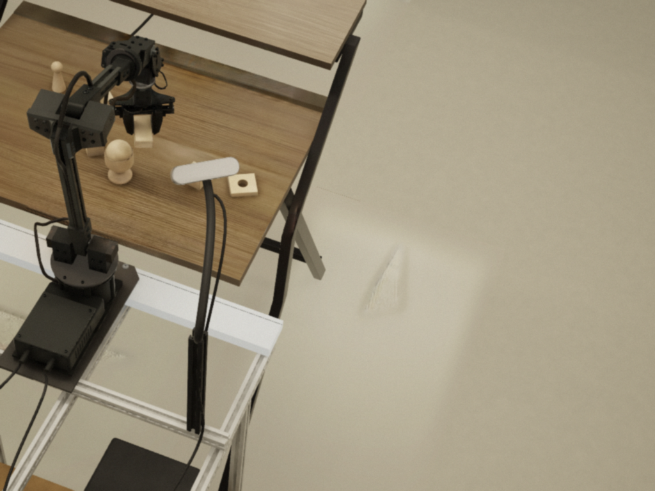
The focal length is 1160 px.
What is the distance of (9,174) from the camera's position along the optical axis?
1.939 m

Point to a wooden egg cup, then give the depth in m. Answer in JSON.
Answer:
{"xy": [115, 174], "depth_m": 1.949}

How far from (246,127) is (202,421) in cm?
63.3

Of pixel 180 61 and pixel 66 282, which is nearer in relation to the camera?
pixel 66 282

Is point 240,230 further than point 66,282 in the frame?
Yes

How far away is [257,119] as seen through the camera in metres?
2.081

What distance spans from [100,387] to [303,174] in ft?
1.846

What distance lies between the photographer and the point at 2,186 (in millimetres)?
1921

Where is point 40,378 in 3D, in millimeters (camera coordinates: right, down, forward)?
(-421, 196, 1704)

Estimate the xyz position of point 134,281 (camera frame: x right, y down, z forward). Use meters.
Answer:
(-0.305, 0.057, 1.834)

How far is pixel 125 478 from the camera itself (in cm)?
188.0

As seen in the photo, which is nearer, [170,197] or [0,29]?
[170,197]

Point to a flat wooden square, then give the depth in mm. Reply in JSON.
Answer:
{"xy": [251, 188], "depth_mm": 1962}

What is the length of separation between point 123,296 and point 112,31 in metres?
0.618

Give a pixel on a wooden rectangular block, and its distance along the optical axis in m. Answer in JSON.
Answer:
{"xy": [146, 139], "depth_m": 1.855}

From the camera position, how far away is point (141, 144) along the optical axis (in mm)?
1857

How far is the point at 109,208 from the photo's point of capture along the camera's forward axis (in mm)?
1915

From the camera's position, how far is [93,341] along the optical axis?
5.759 ft

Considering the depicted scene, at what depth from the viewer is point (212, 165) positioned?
1518mm

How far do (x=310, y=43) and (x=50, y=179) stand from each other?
1.648ft
